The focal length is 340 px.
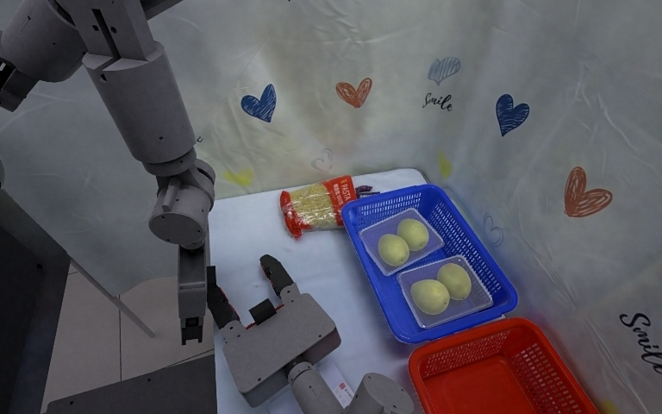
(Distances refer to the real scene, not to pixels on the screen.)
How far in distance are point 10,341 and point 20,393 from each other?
0.153 ft

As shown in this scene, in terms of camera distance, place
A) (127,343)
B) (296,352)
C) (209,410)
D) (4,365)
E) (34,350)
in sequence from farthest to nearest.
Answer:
(127,343)
(209,410)
(296,352)
(34,350)
(4,365)

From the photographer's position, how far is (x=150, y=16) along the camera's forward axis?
32.7 cm

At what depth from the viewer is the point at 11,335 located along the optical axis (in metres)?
0.289

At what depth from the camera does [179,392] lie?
3.118ft

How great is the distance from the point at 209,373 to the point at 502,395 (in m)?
0.768

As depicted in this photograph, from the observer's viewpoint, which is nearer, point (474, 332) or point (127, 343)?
point (474, 332)

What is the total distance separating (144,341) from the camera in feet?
4.679

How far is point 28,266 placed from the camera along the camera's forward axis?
1.074ft

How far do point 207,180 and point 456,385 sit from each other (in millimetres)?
596

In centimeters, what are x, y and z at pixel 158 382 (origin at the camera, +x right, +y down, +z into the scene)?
(-49.0, 49.7, 96.4)

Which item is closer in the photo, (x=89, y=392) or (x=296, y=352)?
(x=296, y=352)

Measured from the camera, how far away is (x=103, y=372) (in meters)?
1.348

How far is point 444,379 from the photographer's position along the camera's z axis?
0.668 m

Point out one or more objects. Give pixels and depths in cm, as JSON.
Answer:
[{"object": "clear plastic pear container", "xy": [378, 241], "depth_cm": 77.9}, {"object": "red plastic bin", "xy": [446, 392], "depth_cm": 65.3}]

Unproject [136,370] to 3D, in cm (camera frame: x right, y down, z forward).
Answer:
(-77.5, 65.1, 135.5)

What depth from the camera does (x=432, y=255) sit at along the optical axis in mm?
850

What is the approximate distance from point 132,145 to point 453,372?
68.0cm
